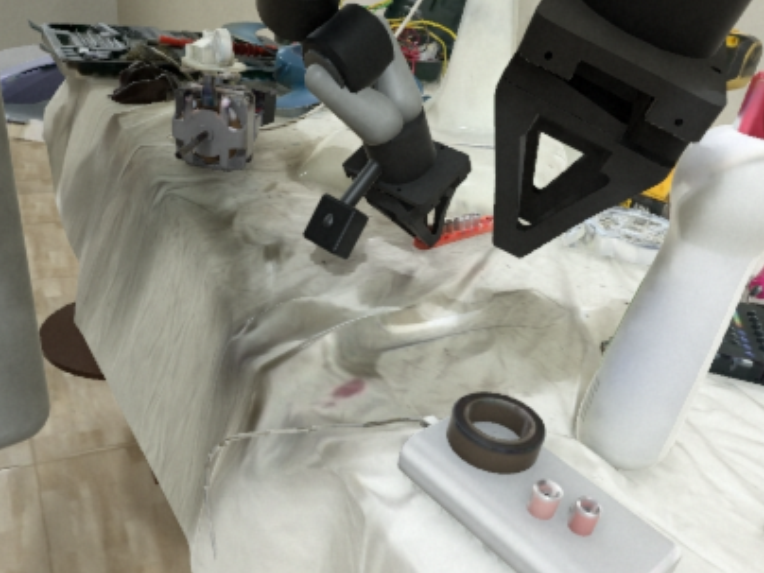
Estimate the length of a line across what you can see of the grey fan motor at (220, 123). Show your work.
Real span: about 13.2 cm
Edges: (213, 169), (233, 53)
Span in pixels = sqrt((233 - 213)^2 + (169 - 53)^2) = 118 px
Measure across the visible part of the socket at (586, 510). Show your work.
Real span: about 2.0 cm
Edges: (576, 532), (593, 497)
Span in pixels = sqrt((593 - 576)^2 + (532 - 497)^2) = 39 px
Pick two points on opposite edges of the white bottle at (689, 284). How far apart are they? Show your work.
Real span: about 20.2 cm
Edges: (603, 459), (762, 140)
Span in pixels = sqrt((762 - 603)^2 + (459 - 140)^2) = 356 px
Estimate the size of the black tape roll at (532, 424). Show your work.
Real span: about 5.2 cm
Edges: (450, 418), (540, 448)
Span in pixels = sqrt((540 - 450)^2 + (448 - 418)^2) = 95 px
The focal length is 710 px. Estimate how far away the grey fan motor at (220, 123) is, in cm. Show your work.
Depth = focal length * real span / span in pixels = 710 * 13.2 / 118 = 79.4 cm
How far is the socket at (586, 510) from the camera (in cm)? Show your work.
Depth = focal length * real span / span in pixels = 710 * 2.0 / 39 = 36.4 cm
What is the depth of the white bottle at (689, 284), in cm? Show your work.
Depth = focal length * real span / span in pixels = 710 * 20.2 / 356 = 40.3 cm
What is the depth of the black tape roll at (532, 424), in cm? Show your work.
Depth = focal length * real span / span in pixels = 710 * 5.2 / 95 = 38.9 cm
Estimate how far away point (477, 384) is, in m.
0.515
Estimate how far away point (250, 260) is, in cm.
62.2
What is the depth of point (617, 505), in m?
0.385
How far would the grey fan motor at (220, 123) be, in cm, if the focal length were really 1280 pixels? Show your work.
Depth = focal length * real span / span in pixels = 1280 * 13.2 / 118 = 143.2 cm
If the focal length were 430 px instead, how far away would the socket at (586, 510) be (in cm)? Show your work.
Depth = focal length * real span / span in pixels = 430 * 2.0 / 39 = 22.1 cm
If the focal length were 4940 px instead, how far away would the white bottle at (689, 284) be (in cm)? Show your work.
Depth = focal length * real span / span in pixels = 4940 * 20.2 / 356 = 280.3 cm
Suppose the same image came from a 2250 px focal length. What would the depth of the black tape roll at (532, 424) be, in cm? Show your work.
Depth = focal length * real span / span in pixels = 2250 * 5.2 / 95 = 123.2 cm
